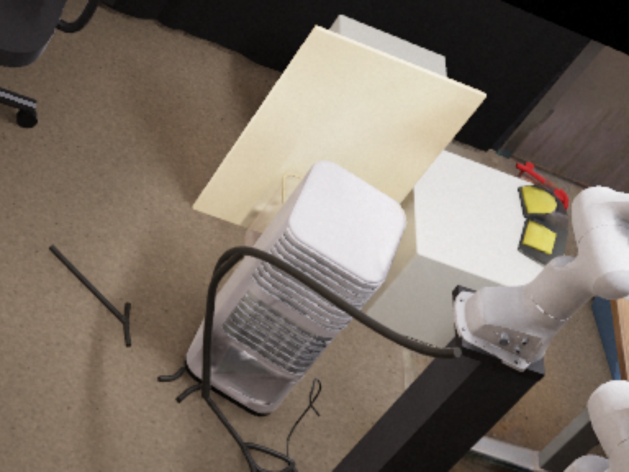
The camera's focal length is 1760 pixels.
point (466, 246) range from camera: 479 cm
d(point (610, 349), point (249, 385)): 135 cm
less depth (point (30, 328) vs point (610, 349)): point (30, 328)
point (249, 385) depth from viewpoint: 441 cm
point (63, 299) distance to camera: 442 cm
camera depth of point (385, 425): 404 cm
